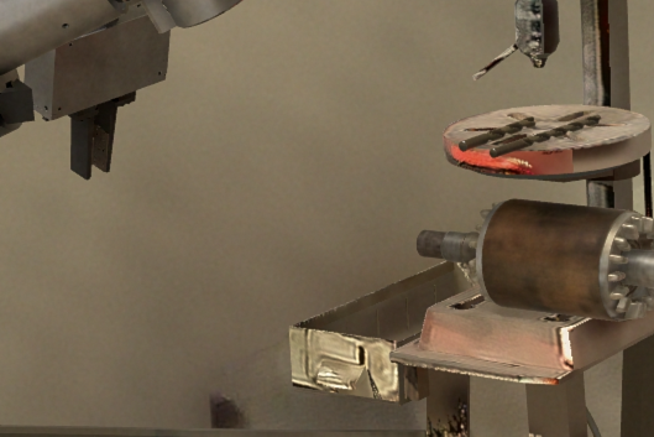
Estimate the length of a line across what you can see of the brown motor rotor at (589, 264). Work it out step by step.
True size ≈ 10.6 cm
Opposite edges: (583, 316), (597, 206)
Size in pixels = sqrt((597 - 583)^2 + (316 - 206)^2) = 111 px
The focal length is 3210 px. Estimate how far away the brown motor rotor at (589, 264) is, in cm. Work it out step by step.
Distance from the camera = focal length * true size / size in pixels = 3210 * 10.6 / 111 = 306.5 cm
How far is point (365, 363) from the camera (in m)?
3.197
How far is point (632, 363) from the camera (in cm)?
337.1
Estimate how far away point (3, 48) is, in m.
2.533
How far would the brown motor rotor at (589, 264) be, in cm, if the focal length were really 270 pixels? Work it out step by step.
Distance from the camera = focal length * true size / size in pixels = 270 * 10.6 / 111 = 25.8 cm
